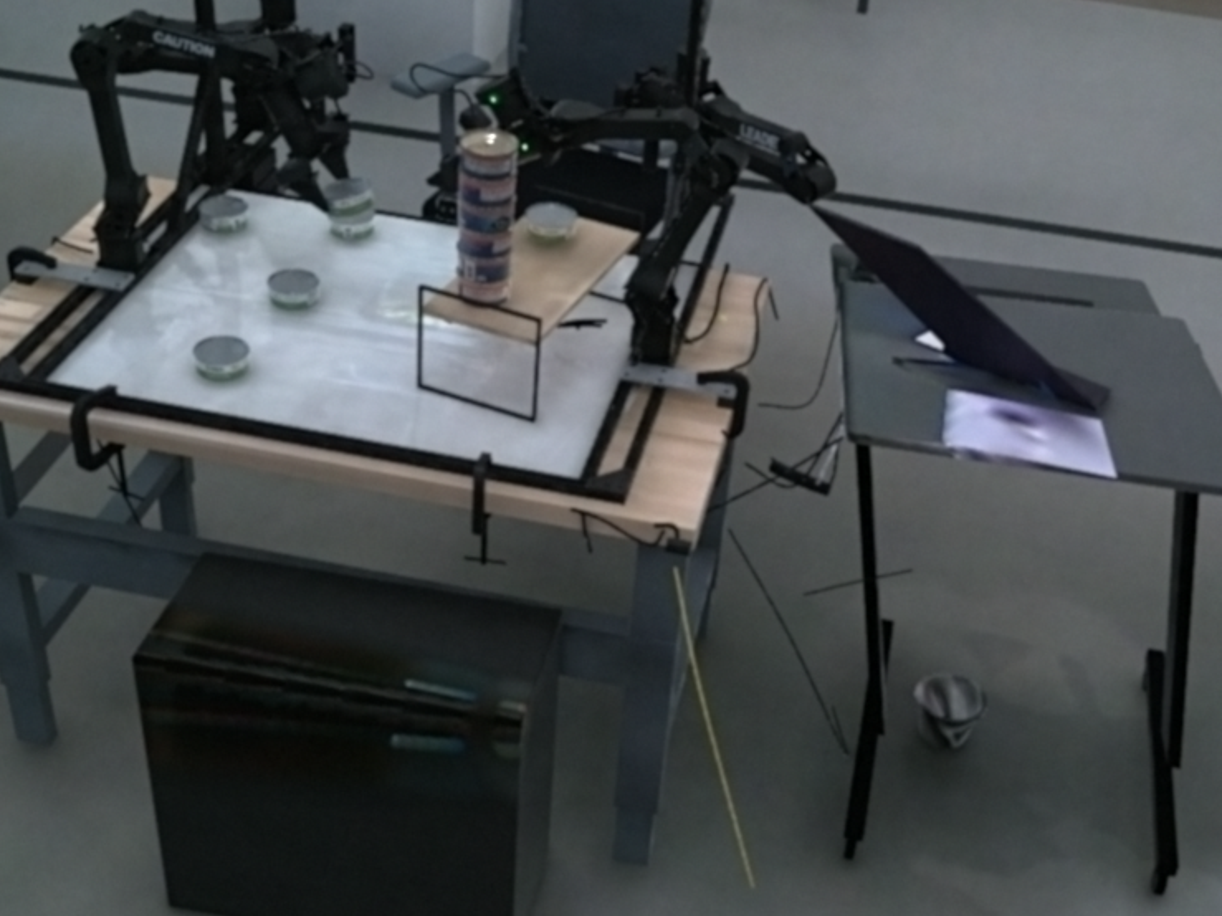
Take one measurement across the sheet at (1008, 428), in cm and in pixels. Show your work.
Physical size ≈ 23.5 cm
Endpoints: (944, 415), (1107, 449)
Apparent size = sqrt((1107 - 944)^2 + (449 - 415)^2) = 167 px
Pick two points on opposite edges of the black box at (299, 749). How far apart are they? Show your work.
Physical size ≈ 64.5 cm
Endpoints: (140, 724), (552, 791)
Apparent size = sqrt((552 - 140)^2 + (791 - 724)^2) = 417 px
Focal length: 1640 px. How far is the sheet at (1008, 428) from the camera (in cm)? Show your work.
Depth = focal length * physical size / apparent size = 1640 * 23.5 / 167 = 230.8 cm
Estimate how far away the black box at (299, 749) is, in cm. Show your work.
Depth = focal length * physical size / apparent size = 1640 * 64.5 / 417 = 253.7 cm
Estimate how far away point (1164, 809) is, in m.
2.955
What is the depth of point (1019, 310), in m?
2.645
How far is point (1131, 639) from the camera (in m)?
3.472
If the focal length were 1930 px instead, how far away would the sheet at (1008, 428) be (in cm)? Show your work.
Depth = focal length * physical size / apparent size = 1930 * 23.5 / 167 = 271.6 cm
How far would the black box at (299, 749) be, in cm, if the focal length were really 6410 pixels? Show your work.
Depth = focal length * physical size / apparent size = 6410 * 64.5 / 417 = 991.5 cm
